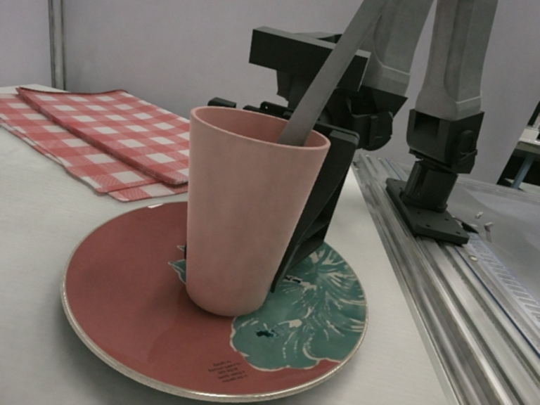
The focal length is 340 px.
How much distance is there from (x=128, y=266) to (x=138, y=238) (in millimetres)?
36

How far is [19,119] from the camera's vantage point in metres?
0.508

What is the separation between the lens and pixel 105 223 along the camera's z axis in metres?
0.275

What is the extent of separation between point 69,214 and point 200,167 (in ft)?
0.653

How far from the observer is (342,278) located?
0.938 ft

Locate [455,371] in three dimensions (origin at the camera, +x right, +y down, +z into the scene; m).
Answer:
(0.142, 0.129, 0.261)

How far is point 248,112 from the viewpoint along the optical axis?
0.247 meters

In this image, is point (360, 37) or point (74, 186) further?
point (74, 186)

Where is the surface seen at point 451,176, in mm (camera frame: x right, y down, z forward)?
(253, -36, 476)

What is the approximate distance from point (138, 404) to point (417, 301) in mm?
270

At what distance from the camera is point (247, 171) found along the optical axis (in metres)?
0.179

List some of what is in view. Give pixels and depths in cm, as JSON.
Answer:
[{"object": "grey table knife", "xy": [318, 99], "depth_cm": 19.4}, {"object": "pink cup", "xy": [238, 165], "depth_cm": 17.8}]

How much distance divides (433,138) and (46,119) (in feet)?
1.884

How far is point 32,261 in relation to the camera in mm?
253

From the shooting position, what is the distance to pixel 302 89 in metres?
0.289

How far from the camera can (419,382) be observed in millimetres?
228

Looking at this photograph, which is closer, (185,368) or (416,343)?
(185,368)

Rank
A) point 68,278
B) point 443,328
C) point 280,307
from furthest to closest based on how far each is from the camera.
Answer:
point 443,328 > point 280,307 > point 68,278
